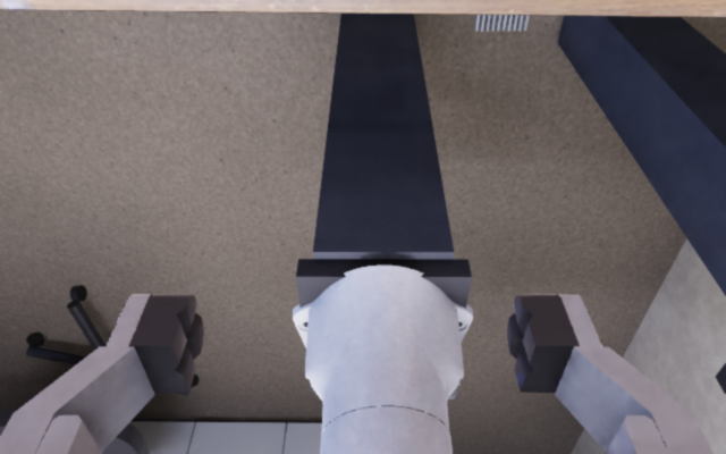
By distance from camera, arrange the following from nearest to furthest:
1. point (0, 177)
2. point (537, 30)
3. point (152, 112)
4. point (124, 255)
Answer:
point (537, 30) < point (152, 112) < point (0, 177) < point (124, 255)

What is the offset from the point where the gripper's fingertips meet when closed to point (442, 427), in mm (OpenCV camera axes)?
(67, 141, 297)

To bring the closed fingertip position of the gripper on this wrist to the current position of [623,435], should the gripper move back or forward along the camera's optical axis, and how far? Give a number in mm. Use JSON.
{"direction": "back", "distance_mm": 35}

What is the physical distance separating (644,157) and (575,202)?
74.3cm

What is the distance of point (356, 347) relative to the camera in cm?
46.7

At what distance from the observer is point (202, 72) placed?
132.9 cm

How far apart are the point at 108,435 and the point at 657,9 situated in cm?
41.5

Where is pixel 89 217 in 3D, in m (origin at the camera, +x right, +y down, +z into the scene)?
(-0.841, -0.030, 1.644)

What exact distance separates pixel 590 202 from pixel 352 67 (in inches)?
40.27

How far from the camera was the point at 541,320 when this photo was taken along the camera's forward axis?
121mm

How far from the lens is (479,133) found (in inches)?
56.49

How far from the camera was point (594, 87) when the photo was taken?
105.7 cm

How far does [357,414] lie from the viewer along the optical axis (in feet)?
1.379

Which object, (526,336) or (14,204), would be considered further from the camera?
(14,204)

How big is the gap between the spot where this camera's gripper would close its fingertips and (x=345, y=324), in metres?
0.362

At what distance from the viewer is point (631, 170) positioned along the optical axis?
4.950ft

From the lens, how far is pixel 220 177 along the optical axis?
1.540 meters

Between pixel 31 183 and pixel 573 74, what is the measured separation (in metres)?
1.527

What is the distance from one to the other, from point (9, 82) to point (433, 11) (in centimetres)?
137.5

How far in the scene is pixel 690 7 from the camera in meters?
0.371

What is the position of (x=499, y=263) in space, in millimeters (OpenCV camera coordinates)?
(448, 121, 1756)

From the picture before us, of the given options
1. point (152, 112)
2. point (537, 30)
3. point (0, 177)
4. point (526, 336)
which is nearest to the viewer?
point (526, 336)

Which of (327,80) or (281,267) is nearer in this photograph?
(327,80)

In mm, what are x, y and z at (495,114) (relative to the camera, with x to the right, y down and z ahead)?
(345, -294, 1397)

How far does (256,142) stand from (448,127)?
0.520 meters

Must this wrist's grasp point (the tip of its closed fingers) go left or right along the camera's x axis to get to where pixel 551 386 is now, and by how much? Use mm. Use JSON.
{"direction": "right", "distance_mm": 46}

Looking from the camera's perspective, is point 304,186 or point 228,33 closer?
point 228,33
